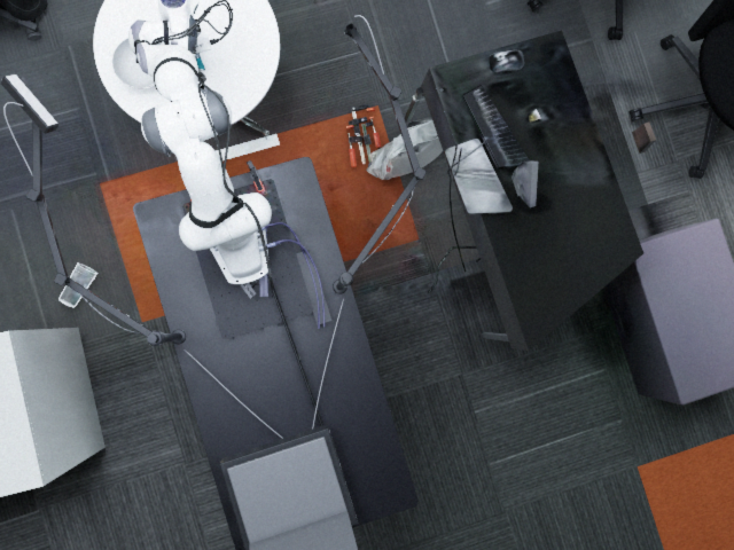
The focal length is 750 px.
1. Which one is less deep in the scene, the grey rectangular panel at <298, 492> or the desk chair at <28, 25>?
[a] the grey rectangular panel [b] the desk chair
[a] the grey rectangular panel
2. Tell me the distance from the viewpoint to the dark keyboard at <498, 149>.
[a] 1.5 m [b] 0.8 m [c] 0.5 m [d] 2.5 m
[d] 2.5 m
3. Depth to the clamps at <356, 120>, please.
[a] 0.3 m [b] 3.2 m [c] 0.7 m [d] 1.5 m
[b] 3.2 m
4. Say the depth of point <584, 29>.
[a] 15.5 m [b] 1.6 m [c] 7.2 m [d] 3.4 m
[d] 3.4 m
